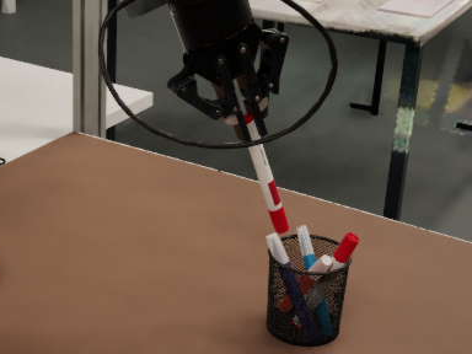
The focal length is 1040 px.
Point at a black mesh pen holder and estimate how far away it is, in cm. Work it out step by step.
Pixel: (285, 333)
Endpoints: (268, 285), (344, 298)
Size in pixels = sqrt((344 - 268)**2 + (298 - 285)**2) = 77 px
True size ~ 8.4 cm
Depth = focal length * true size / size in pixels = 1040 * 8.4 / 77 = 113.5 cm
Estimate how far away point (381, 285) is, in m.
1.267
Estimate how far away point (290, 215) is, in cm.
143.9
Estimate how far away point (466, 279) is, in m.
1.288
